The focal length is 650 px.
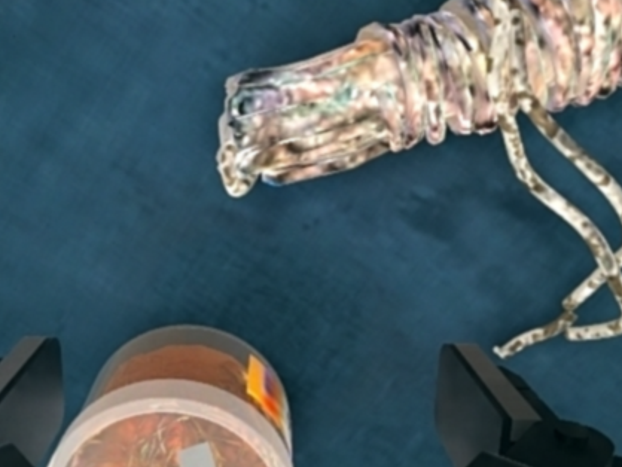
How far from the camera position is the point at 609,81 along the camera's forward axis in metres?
0.219

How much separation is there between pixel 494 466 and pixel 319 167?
0.485 feet

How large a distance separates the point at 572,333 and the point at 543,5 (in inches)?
4.61

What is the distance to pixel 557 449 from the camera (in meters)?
0.099

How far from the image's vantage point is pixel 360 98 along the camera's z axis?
0.209 metres

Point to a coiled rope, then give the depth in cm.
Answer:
(265, 127), 20.0 cm

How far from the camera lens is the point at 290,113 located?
0.202 metres

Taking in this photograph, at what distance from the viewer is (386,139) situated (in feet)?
0.736

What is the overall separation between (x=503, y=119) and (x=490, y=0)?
36 millimetres

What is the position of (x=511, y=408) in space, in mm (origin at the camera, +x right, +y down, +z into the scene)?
(34, 30, 114)

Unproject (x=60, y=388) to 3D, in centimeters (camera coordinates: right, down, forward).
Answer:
(-5.7, 3.5, 13.9)

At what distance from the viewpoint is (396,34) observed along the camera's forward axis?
20.5cm

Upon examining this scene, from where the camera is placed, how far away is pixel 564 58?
20.9 cm

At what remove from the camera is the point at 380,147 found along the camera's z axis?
0.224 meters

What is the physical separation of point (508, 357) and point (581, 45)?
0.120 metres
